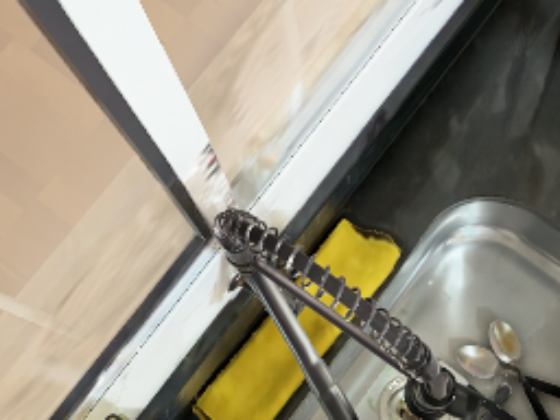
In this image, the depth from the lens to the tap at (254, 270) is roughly 1.0m.
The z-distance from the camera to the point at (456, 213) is 1.4m.
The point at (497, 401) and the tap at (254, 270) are 0.5m apart.
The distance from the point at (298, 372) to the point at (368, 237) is 0.2m.
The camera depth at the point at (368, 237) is 1.3m.
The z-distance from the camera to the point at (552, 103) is 1.3m.
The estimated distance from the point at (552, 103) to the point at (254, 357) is 0.5m.
